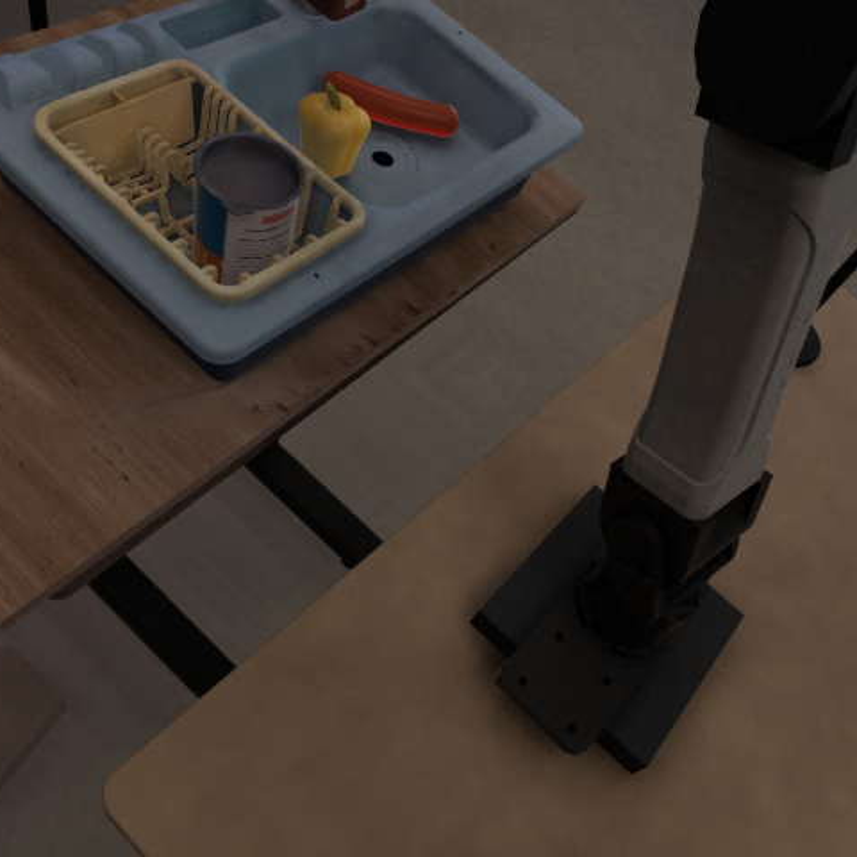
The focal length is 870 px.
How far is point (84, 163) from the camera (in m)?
0.528
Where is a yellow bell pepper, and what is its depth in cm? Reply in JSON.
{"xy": [324, 136], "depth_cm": 62.9}
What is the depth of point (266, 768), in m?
0.490
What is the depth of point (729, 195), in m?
0.360
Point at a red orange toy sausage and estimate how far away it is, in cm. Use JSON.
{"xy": [409, 113], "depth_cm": 71.5}
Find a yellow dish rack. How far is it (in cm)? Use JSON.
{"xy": [125, 108], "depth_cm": 56.9}
